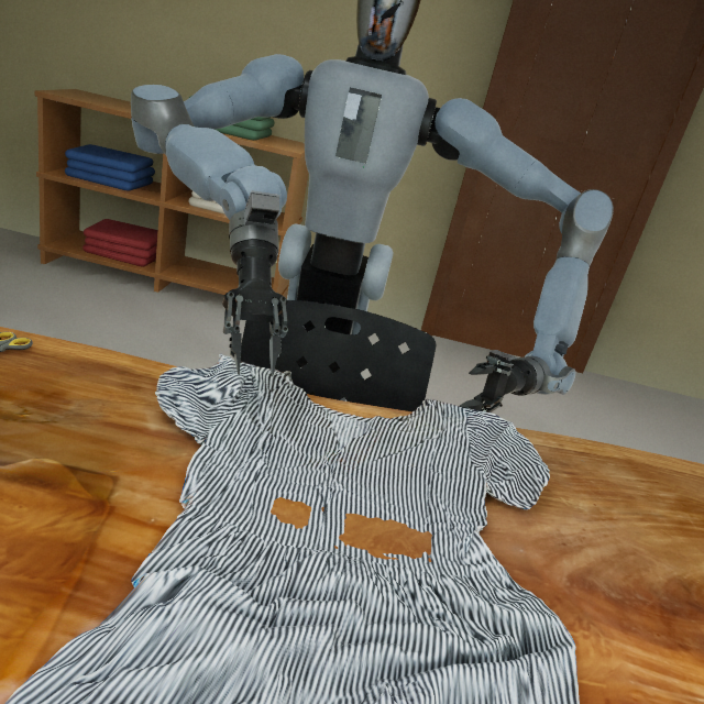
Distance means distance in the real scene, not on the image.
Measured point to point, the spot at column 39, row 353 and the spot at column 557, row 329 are 38.4 inches apart.
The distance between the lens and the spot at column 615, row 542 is 35.5 inches.
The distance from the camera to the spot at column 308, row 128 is 53.5 inches.
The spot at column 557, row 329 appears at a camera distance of 48.8 inches.
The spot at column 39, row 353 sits 41.6 inches from the camera.
